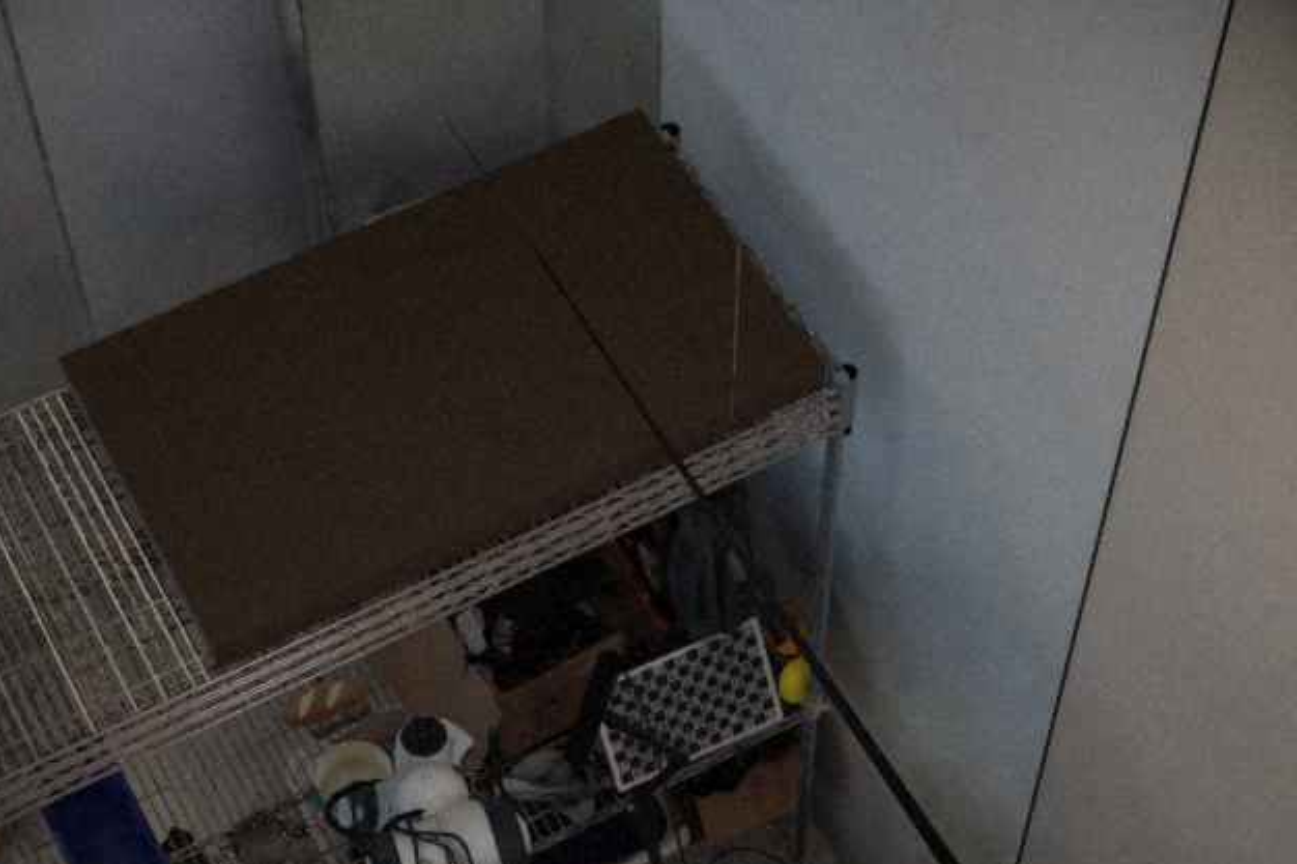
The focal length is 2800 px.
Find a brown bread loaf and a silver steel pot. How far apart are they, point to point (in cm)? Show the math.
Brown bread loaf: at (303, 703), depth ≈ 455.4 cm
Silver steel pot: at (270, 848), depth ≈ 446.7 cm
Difference across the image ≈ 22.8 cm
Depth difference = 455.4 - 446.7 = 8.7 cm
Total distance = √(difference across the image² + depth difference²) = √(22.8² + 8.7²) = 24.4 cm
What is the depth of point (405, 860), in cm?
366.4
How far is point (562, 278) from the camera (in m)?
3.88
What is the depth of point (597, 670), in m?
3.85
